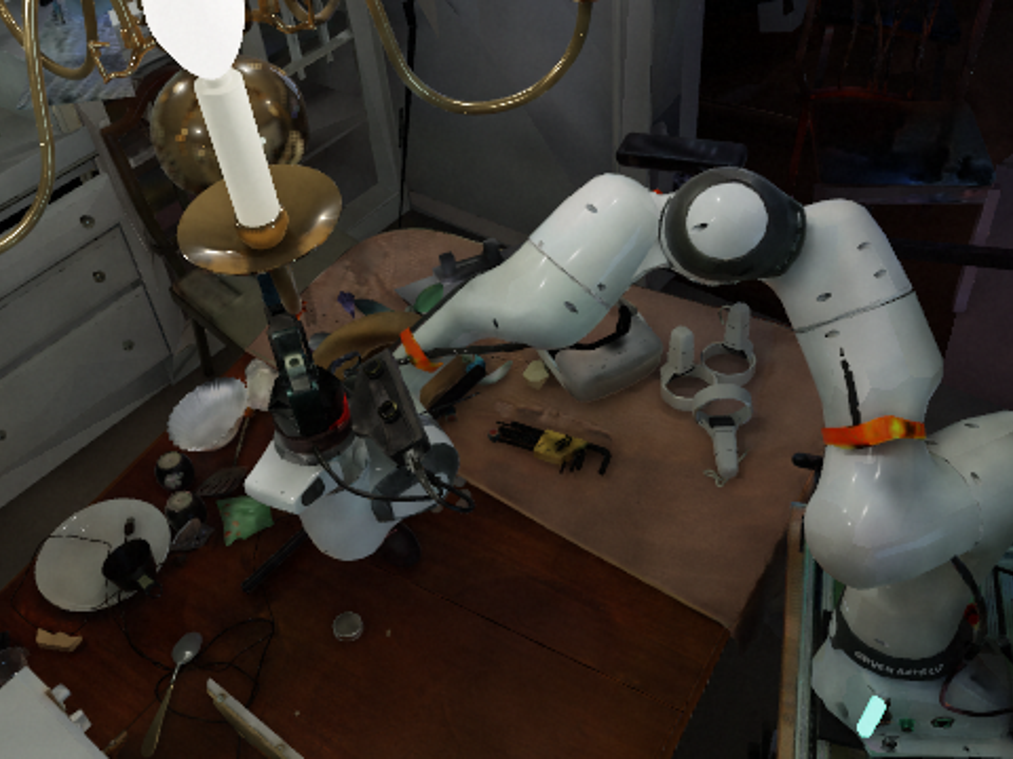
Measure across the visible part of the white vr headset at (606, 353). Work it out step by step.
Physical span ≈ 18.0 cm
Edge pixels: (559, 383), (649, 327)
Span in the image = √((649 - 559)² + (383 - 327)²) = 106 px
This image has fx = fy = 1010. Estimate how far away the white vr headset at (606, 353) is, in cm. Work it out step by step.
Distance from the camera = focal length · physical span / span in the image = 1010 · 18.0 / 106 = 171.5 cm
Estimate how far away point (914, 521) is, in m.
0.893
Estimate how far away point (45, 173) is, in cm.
68.2
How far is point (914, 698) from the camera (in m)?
1.075
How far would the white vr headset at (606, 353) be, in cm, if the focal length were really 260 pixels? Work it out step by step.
Distance from the camera = focal length · physical span / span in the image = 260 · 18.0 / 106 = 44.2 cm
